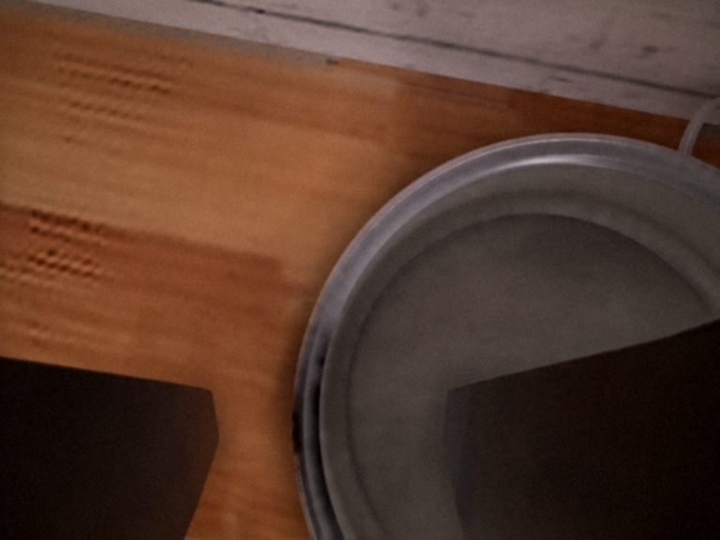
point column 482, row 289 or point column 146, row 422 farther away ... point column 482, row 289
camera-to-point column 519, row 267 distance (inches) ... 4.5
depth of point column 549, row 173 (inches) ... 4.1
